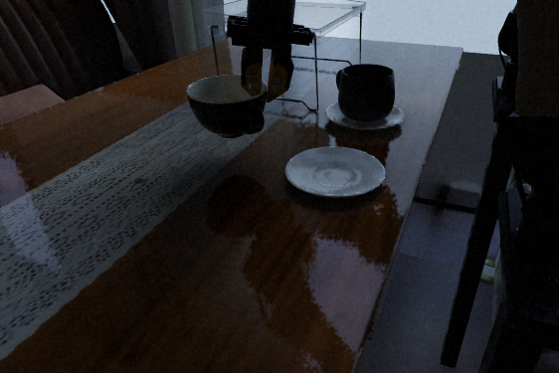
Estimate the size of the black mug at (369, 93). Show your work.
Actual span ≈ 9.1 cm
Opposite edges: (338, 93), (394, 93)
Span in the image = 394 − 338 = 56 px
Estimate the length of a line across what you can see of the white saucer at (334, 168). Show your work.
Actual span ≈ 12.8 cm
Opposite edges: (285, 172), (384, 172)
Span in the image = 384 − 285 = 99 px
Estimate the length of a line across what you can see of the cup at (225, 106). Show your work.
Actual span ≈ 9.3 cm
Opposite edges: (190, 106), (264, 106)
Span in the image = 264 − 190 = 74 px
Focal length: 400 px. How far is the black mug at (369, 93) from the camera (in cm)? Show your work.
Depth = focal length × actual span / span in the image = 400 × 9.1 / 56 = 65.0 cm
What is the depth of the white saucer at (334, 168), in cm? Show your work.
Depth = focal length × actual span / span in the image = 400 × 12.8 / 99 = 51.7 cm
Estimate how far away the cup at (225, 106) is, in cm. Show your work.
Depth = focal length × actual span / span in the image = 400 × 9.3 / 74 = 50.3 cm
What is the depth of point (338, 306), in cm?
34.9
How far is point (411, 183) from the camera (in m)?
0.520
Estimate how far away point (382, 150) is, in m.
0.599
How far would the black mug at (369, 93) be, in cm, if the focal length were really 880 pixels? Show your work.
Depth = focal length × actual span / span in the image = 880 × 9.1 / 56 = 143.0 cm
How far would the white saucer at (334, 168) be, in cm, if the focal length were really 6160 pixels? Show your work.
Depth = focal length × actual span / span in the image = 6160 × 12.8 / 99 = 796.4 cm
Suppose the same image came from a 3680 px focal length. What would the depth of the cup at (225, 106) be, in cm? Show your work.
Depth = focal length × actual span / span in the image = 3680 × 9.3 / 74 = 462.5 cm
